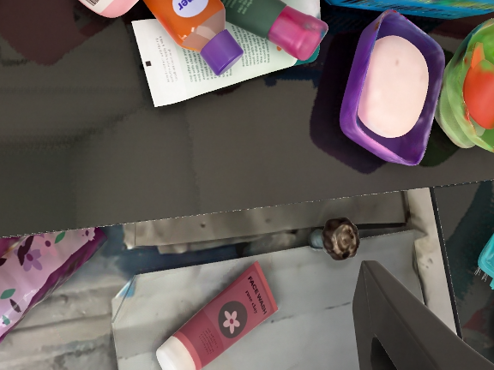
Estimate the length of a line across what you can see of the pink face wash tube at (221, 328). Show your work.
Actual size ≈ 5.5 cm
Opposite edges: (203, 307), (234, 343)
Size in the image = √((234 − 203)² + (343 − 307)²) = 48 px
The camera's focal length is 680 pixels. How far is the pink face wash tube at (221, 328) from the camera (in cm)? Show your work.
Depth = focal length × actual size / size in the image = 680 × 5.5 / 48 = 77.9 cm
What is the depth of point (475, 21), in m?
0.644
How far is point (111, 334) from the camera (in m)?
0.717
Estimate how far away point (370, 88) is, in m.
0.523
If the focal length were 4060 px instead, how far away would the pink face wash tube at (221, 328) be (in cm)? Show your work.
Depth = focal length × actual size / size in the image = 4060 × 5.5 / 48 = 465.2 cm
